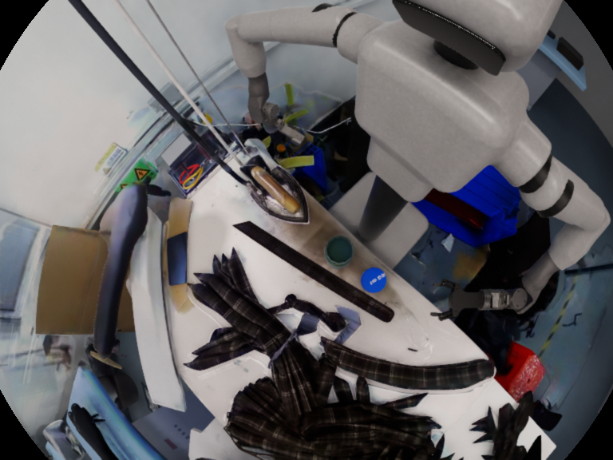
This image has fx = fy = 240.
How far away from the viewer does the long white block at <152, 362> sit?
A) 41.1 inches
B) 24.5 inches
B

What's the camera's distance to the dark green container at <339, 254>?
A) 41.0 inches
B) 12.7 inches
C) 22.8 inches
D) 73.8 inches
C

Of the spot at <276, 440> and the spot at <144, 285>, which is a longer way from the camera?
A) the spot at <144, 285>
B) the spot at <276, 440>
A

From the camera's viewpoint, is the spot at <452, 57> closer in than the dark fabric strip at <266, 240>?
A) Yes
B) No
A

